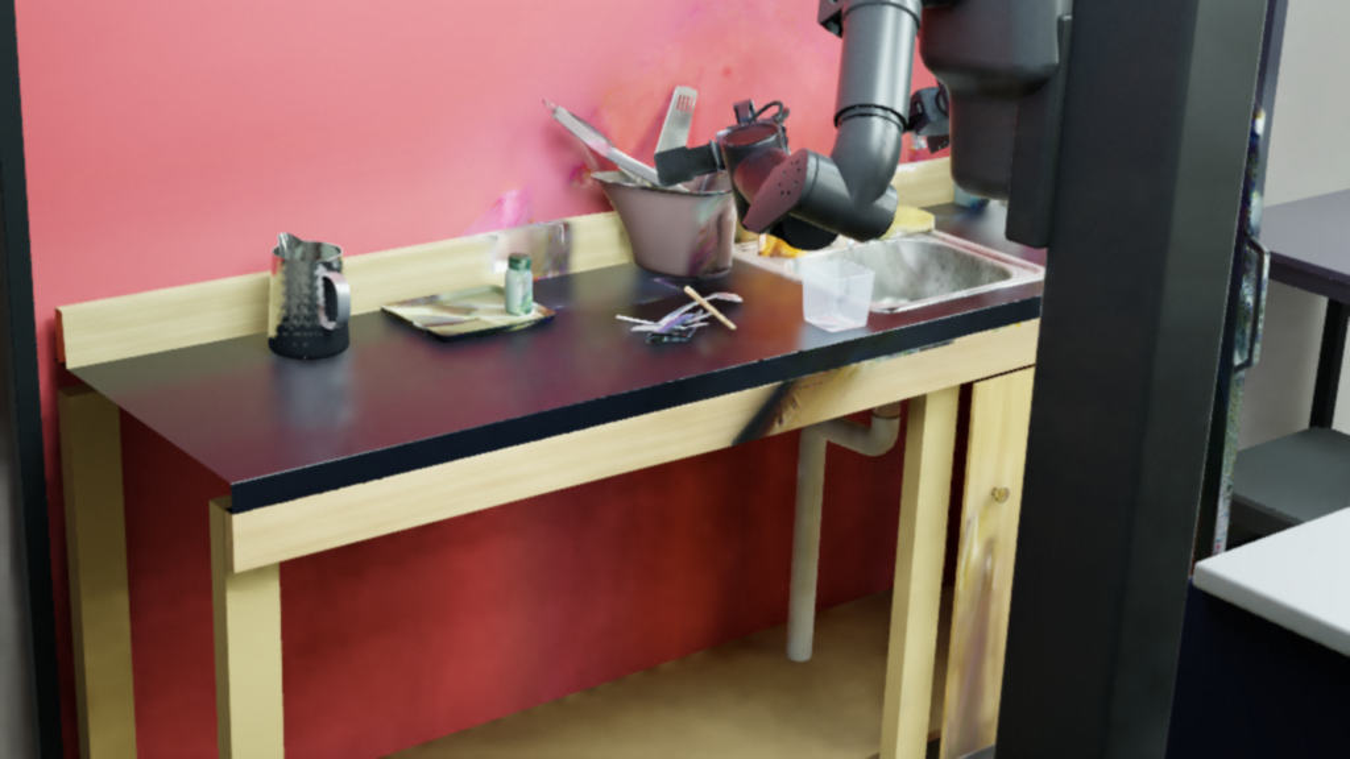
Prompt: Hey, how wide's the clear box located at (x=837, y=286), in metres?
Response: 0.10 meters

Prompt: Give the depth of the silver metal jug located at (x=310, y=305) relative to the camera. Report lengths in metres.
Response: 2.79 meters

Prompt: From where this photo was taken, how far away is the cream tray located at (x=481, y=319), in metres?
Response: 2.99 meters

